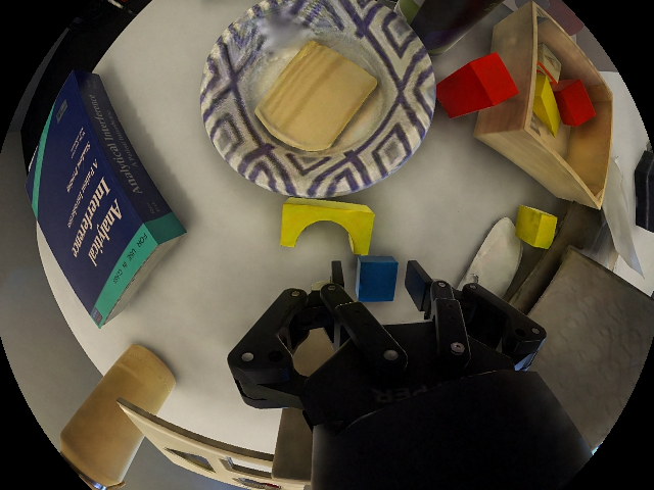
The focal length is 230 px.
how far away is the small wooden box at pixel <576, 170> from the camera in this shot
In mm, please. roughly 127 millimetres
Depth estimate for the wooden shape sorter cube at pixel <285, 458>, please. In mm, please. roughly 85 millimetres
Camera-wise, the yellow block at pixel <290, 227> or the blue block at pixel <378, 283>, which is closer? the yellow block
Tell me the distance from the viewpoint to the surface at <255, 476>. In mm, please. roughly 102 millimetres
